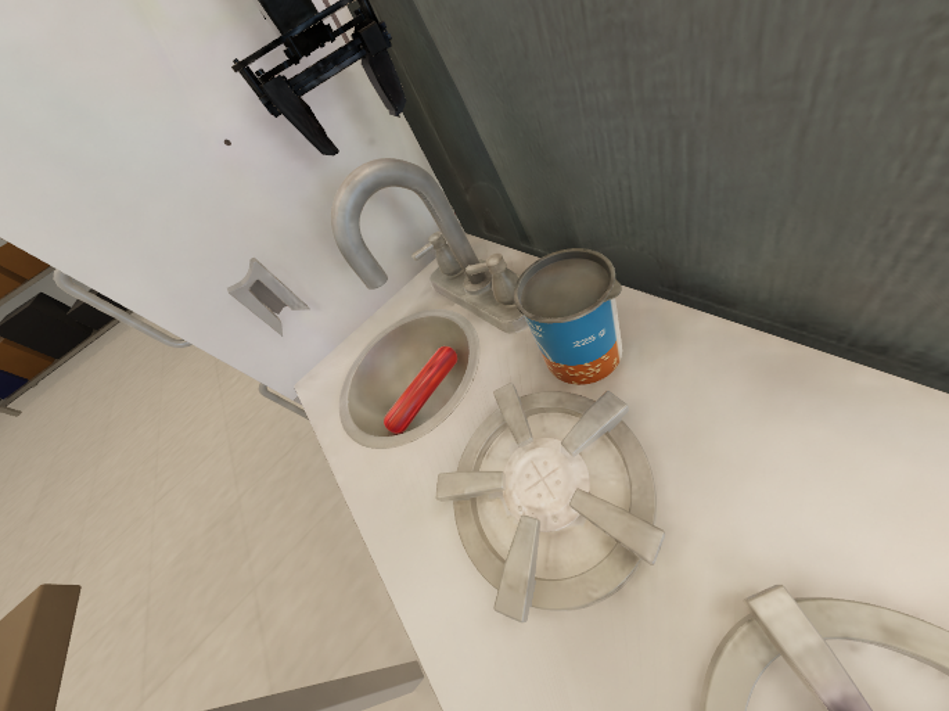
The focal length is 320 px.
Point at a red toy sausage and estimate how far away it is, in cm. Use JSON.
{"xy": [430, 376], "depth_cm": 33.7}
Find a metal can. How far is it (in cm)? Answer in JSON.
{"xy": [550, 286], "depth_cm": 22.0}
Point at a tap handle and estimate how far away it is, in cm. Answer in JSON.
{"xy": [498, 266], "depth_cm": 28.0}
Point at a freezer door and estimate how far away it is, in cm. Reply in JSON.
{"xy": [129, 320], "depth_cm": 31.1}
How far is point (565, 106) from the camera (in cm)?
25.7
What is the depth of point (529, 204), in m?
0.393
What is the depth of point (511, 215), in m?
0.441
